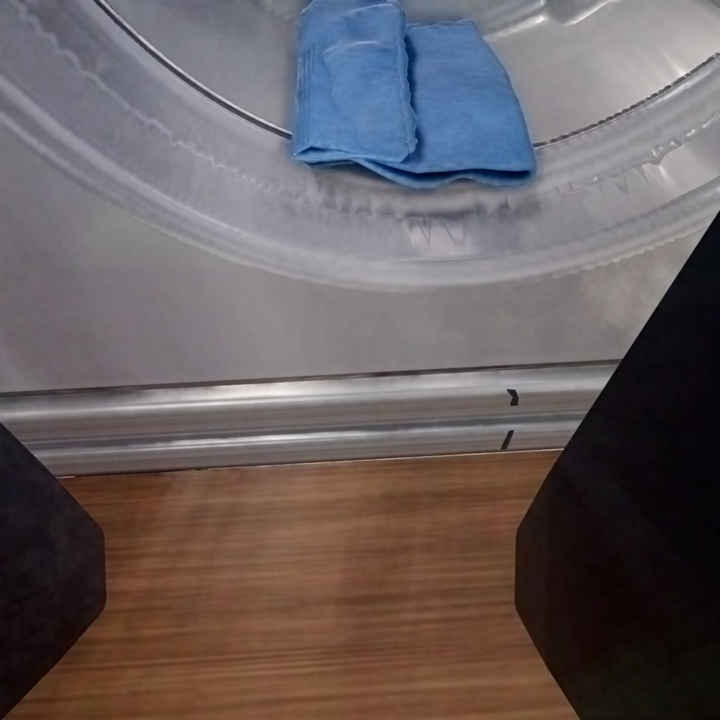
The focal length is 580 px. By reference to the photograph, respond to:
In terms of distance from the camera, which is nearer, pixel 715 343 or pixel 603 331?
pixel 715 343

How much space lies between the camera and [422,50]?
209 mm

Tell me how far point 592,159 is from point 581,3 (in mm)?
81

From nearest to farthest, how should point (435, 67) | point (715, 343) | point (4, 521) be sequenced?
point (715, 343), point (4, 521), point (435, 67)

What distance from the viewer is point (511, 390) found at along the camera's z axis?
0.658 ft

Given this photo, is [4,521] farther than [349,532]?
No

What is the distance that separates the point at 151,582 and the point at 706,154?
0.218 m

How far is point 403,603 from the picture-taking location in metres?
0.188

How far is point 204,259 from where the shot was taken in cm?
16.4

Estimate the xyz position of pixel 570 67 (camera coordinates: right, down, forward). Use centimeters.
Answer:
(7.3, -10.2, 20.3)

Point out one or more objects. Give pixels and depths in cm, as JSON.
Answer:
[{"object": "blue cloth", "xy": [373, 70], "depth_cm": 17.9}]

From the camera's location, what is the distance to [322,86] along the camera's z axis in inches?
6.89

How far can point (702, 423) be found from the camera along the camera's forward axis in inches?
1.62

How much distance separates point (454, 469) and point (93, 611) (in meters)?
0.159

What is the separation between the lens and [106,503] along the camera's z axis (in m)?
0.214

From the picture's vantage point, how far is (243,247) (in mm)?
164

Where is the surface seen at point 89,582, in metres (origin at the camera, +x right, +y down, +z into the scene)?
(-0.037, 0.030, 0.079)

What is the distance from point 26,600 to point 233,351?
0.130 meters
